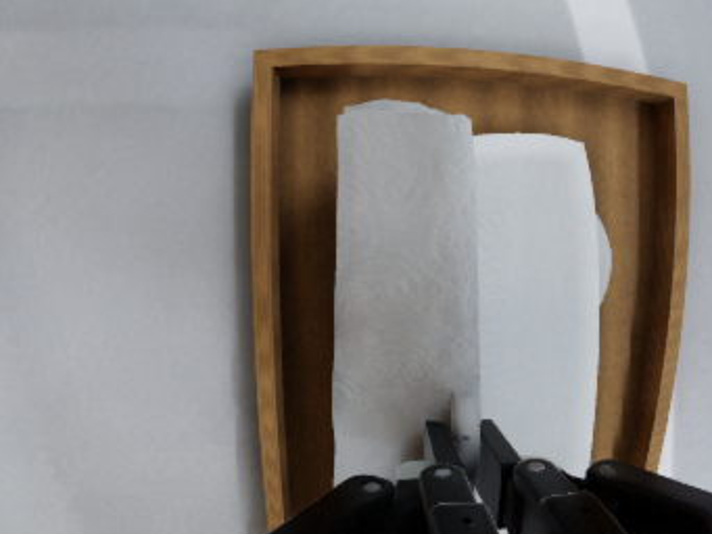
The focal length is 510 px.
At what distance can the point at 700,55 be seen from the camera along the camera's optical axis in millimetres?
210

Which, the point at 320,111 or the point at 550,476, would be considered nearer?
the point at 550,476

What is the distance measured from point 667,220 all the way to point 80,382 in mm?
299

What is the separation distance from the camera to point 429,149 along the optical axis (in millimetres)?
151

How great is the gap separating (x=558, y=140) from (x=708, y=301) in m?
0.121

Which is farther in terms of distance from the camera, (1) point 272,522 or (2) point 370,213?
(1) point 272,522

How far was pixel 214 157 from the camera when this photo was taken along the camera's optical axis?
0.223 m

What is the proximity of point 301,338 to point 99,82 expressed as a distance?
0.165 m

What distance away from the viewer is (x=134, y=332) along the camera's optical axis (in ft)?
0.756

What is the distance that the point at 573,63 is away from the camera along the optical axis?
0.624 feet

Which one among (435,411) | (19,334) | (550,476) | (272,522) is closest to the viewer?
(550,476)

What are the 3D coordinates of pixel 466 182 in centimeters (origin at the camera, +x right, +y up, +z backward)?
(3.3, 2.6, -15.0)

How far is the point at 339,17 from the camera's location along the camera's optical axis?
0.217m

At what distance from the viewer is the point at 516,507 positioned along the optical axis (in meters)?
0.115

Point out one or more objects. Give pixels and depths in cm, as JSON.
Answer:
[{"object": "wooden tray wall", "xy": [508, 71], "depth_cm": 19.4}]

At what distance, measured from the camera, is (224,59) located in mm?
220

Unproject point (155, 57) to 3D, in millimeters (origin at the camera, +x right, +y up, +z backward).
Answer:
(-96, 105, -221)

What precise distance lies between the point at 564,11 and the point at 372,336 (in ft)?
0.605
